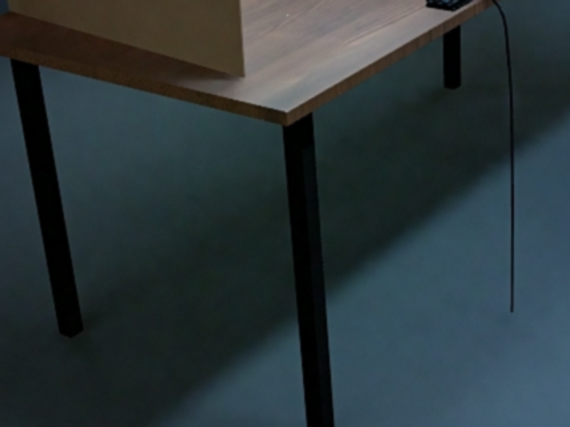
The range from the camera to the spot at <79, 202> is 11.8 feet.
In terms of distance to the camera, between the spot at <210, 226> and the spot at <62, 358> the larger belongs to the spot at <210, 226>.
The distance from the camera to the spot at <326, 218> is 11.2 feet.
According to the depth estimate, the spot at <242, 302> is 10.1 feet from the camera.
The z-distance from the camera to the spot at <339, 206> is 11.4 feet.
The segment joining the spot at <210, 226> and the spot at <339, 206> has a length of 1.1 feet.
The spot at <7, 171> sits 12.5 feet from the camera.
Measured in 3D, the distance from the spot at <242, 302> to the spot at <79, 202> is 2.4 feet.
